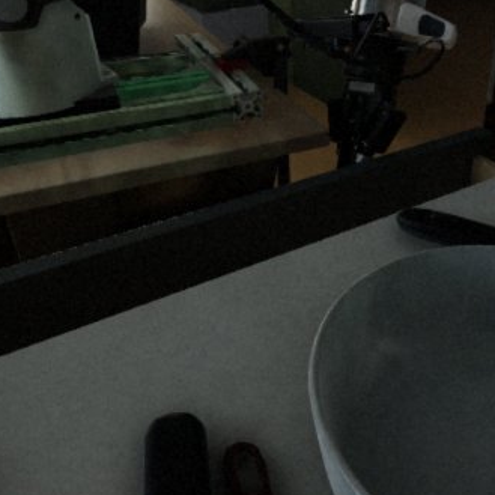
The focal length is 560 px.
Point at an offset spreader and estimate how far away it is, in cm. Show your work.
Position in the image: (169, 459)
Edge pixels: (142, 476), (210, 476)
Size in the image = 210 - 142 = 68 px
Real size ≈ 3.0 cm
Distance from the camera = focal length · real size / size in the image = 560 · 3.0 / 68 = 24.7 cm
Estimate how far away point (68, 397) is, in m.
0.303
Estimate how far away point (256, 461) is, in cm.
26.2
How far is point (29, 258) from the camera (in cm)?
58.2
